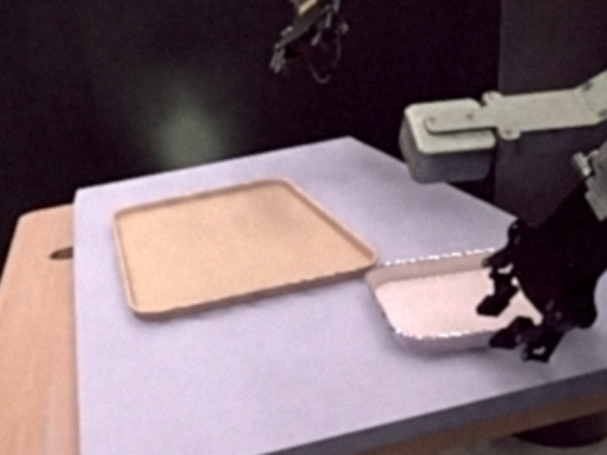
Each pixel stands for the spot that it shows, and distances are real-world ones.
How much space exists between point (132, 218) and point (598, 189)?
0.65 m

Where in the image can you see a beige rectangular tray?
[292,236]

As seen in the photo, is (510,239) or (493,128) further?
(510,239)

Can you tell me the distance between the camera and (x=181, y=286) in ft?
2.32

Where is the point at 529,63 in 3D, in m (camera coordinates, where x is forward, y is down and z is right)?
(0.829, -0.178, 0.246)

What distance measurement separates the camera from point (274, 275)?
712mm

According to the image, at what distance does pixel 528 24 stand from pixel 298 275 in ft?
1.25

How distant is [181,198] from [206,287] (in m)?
0.31

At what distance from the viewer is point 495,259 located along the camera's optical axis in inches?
21.15

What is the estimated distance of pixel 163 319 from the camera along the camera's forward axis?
0.64 meters

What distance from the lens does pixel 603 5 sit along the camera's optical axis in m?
0.78

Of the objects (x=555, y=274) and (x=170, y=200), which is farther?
(x=170, y=200)

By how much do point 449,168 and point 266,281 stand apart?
34.6cm

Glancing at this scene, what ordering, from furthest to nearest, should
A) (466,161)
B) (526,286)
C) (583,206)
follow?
(526,286), (583,206), (466,161)

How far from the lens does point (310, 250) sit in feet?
2.53

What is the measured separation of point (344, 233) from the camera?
788 millimetres

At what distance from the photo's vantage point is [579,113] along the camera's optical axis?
1.285 feet

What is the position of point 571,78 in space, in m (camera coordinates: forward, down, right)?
(0.808, -0.156, 0.283)
